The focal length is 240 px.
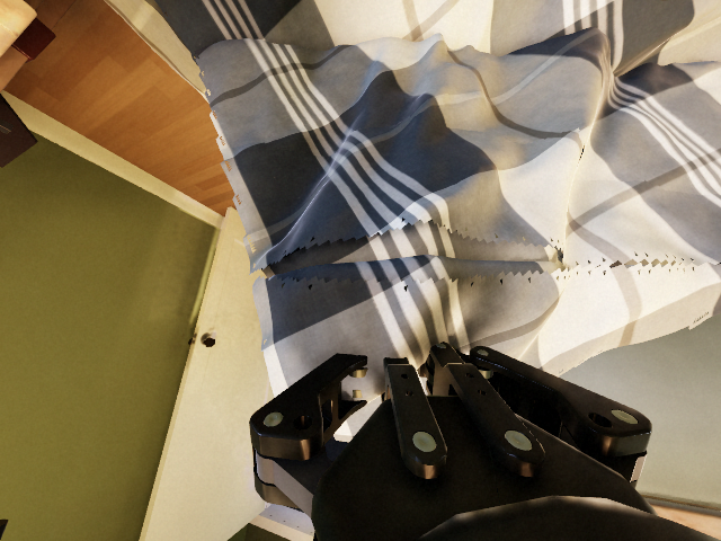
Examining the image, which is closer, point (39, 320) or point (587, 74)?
point (587, 74)

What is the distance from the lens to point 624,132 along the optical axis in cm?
21.1

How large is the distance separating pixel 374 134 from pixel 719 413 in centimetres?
181.7

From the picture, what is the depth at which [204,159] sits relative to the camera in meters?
1.269

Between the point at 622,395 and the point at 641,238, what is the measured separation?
151.7cm

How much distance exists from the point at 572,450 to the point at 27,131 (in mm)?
562

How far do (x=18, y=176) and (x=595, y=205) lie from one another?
180.6 centimetres

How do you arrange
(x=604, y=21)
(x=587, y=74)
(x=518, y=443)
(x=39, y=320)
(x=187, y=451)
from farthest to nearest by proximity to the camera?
(x=187, y=451) → (x=39, y=320) → (x=604, y=21) → (x=587, y=74) → (x=518, y=443)

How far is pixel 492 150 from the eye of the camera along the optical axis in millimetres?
156

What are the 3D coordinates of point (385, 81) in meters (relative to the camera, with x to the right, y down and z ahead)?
(0.022, -0.160, 0.201)

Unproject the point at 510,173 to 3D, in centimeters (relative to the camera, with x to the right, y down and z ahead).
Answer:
(10.1, -6.5, 15.8)

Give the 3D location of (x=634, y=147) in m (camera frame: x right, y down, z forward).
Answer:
(0.239, -0.107, 0.206)

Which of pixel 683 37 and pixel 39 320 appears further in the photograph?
pixel 39 320

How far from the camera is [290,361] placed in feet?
0.393

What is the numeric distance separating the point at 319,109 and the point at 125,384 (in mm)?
1673

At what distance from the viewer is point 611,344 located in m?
0.180

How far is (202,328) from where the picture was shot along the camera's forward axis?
1359 mm

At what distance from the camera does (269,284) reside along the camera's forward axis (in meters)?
0.139

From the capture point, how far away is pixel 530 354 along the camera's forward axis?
16.7cm

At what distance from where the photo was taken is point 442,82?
18.1 centimetres

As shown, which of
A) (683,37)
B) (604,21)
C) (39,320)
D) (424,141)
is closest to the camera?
(424,141)

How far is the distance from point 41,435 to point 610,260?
1.782 meters

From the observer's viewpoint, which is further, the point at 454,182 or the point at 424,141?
the point at 424,141
